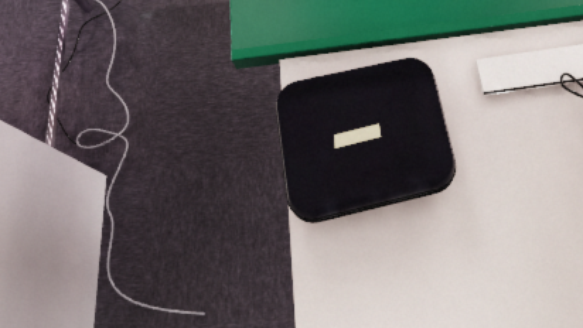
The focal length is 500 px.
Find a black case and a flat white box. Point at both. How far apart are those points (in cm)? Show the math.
Black case: pixel (374, 163), depth ≈ 77.2 cm
Flat white box: pixel (538, 75), depth ≈ 89.6 cm
Offset in the image plane ≈ 33.9 cm
Depth offset = 89.6 − 77.2 = 12.4 cm
Straight-line distance = √(offset in the image plane² + depth offset²) = √(33.9² + 12.4²) = 36.1 cm
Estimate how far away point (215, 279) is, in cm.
152.6
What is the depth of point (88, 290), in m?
1.50
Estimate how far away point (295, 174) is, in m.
0.78
